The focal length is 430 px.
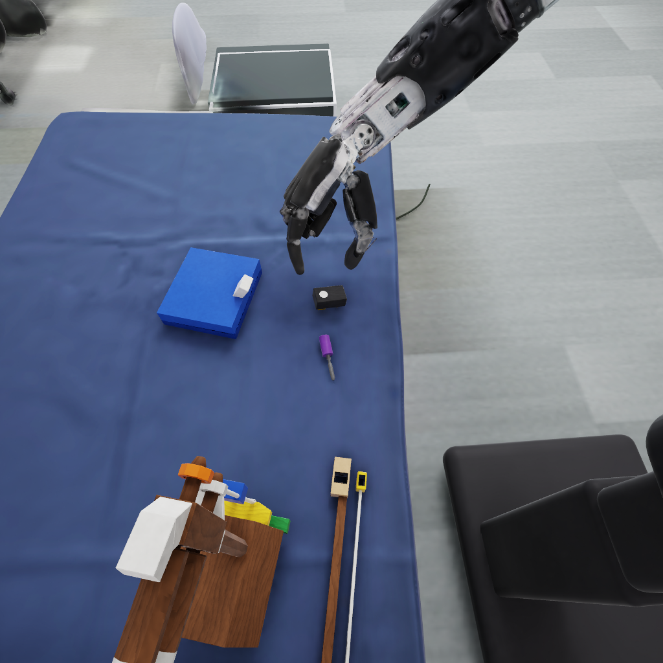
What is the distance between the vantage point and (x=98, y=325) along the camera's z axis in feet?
1.837

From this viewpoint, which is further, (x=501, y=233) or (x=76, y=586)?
(x=501, y=233)

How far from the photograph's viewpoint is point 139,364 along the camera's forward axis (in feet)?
1.743

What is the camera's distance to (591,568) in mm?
580

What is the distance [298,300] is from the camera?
583mm

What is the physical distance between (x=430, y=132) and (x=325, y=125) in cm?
133.6

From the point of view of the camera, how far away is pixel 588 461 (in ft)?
3.485

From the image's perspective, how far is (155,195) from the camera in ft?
2.247

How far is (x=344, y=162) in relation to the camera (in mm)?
484

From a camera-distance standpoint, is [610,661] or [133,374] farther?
[610,661]

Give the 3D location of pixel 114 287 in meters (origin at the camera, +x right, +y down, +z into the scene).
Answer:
(-0.301, -0.062, 0.592)

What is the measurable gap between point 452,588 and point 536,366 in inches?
27.11

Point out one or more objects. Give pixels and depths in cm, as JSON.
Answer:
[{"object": "bow", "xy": [344, 465], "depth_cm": 45.5}, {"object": "black block", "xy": [324, 299], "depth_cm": 54.6}, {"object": "tin", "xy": [212, 309], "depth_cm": 53.9}, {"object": "erhu", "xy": [234, 618], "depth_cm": 32.9}]

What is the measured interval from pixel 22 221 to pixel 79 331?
0.244m

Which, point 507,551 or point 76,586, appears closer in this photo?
point 76,586

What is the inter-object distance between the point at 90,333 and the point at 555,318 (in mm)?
1370

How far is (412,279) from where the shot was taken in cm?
149.9

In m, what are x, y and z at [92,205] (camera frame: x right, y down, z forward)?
(-0.377, -0.199, 0.673)
